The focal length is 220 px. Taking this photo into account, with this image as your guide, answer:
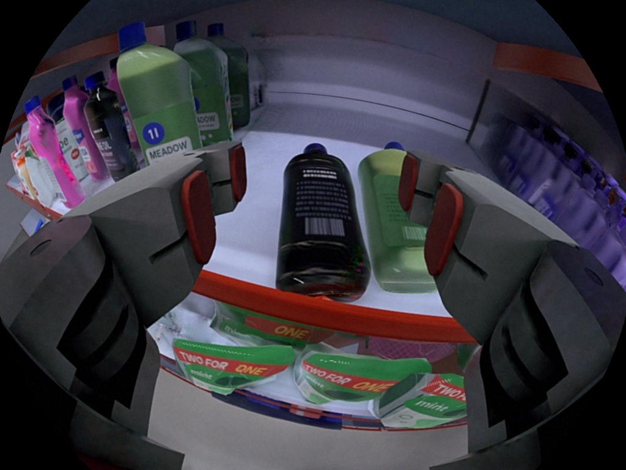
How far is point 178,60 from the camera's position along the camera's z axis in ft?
0.486

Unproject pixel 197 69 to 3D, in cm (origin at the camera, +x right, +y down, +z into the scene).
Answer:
(-15.7, -22.5, 21.5)

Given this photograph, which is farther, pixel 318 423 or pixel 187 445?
pixel 187 445

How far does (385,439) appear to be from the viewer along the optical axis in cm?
55.1

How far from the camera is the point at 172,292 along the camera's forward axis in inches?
2.22

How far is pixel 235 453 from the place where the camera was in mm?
491

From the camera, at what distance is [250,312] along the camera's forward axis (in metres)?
0.290

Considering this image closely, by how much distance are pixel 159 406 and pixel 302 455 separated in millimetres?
593

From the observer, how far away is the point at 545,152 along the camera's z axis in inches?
7.87

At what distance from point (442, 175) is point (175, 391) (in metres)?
1.039

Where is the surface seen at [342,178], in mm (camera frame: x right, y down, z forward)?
(28, -54, 206)

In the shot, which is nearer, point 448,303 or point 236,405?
point 448,303

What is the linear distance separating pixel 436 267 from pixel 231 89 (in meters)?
0.437

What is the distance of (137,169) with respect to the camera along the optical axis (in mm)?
265

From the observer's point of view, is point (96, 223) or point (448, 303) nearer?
point (96, 223)

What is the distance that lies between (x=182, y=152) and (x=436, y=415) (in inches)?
19.93

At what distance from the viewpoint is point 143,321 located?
47 mm
